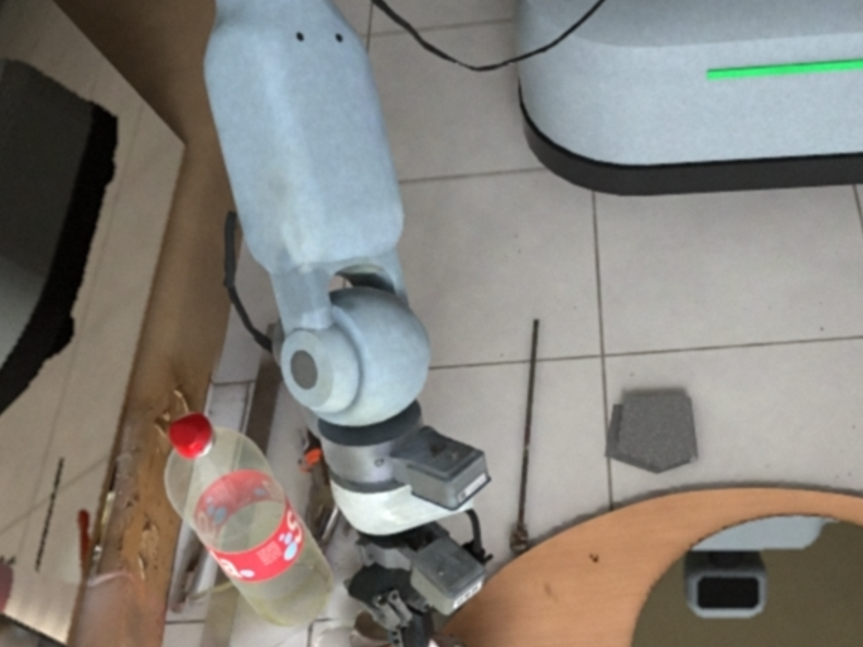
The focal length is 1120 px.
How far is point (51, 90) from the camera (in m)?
1.157
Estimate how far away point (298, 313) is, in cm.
73.1
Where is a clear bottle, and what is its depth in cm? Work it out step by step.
Pixel: (264, 571)
Endpoints: (211, 553), (292, 504)
Size in the image = sqrt((292 - 211)^2 + (553 - 504)^2) = 95 px
Physical size: about 8.1 cm
Distance from the camera = focal length * physical size / size in the image = 1120 * 8.1 / 95 = 95.5 cm
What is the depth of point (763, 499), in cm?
111.5
